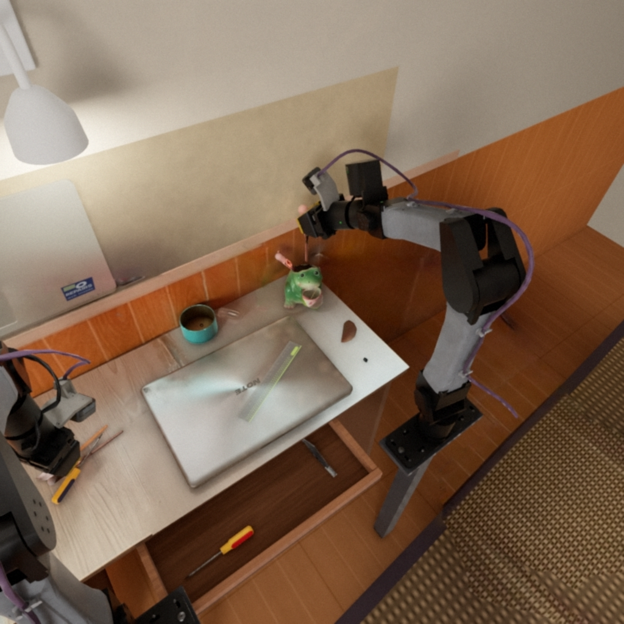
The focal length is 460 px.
Does the silver laptop located at (227, 380) lie beyond 40 centimeters of the camera? (yes/no) Answer: Yes
Estimate the true distance between the silver laptop located at (227, 380) and the teal tin can located at (187, 318). I need it in centimeters. Number only. Answer: 20.3
Tell me how far it is between the green frog holder located at (299, 289) and the spot at (13, 445). I need it in centimeters. Number only. Answer: 62.8
So how far is the spot at (209, 328) from the clear ruler located at (273, 376), in centimeters? Number only. Answer: 18.3
Along the viewing direction, how far away is the spot at (13, 445), in centimeters? Number only. Answer: 65.3
Estimate how far from the lens the green frog holder located at (299, 289) is. I need it in centimeters. Number only. Answer: 107.7
Does the teal tin can located at (187, 318) lie beyond 200 centimeters of the camera? (yes/no) Answer: No
